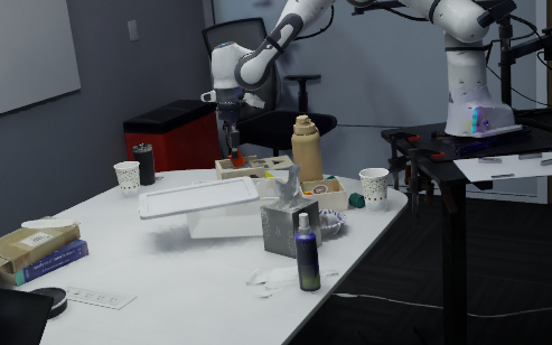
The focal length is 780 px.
[request] Quick one: depth of the brown cardboard box at pixel column 7, row 252?
A. 2.04 meters B. 0.95 meters
[reply] A
[request] Range to point column 22, row 239?
A. 0.99 meters B. 0.47 meters C. 0.22 meters D. 2.12 meters
[reply] D
[request] closer one? the paper cup at pixel column 375, row 182 / point column 48, row 339
A. point column 48, row 339 B. the paper cup at pixel column 375, row 182
[reply] A
[request] quick q: point column 117, row 240 farther from cam than the crumpled napkin at pixel column 280, row 277?
A. No B. Yes
[reply] B
